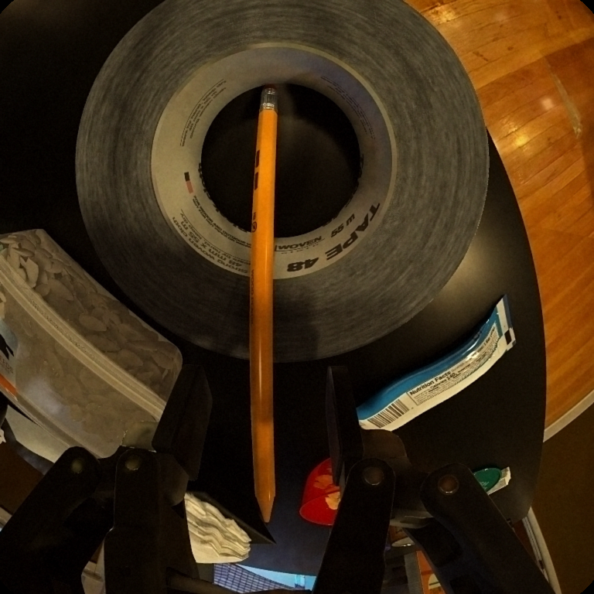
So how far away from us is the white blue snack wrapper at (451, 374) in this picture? roughly 16.5 centimeters
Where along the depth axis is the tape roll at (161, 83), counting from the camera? roughly 6.5 centimeters
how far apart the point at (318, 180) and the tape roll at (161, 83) roughly 8.3 centimeters
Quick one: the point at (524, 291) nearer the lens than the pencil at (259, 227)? no
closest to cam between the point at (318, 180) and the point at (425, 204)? the point at (425, 204)
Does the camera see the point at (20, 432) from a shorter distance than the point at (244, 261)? no
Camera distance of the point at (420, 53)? roughly 6.0 centimeters
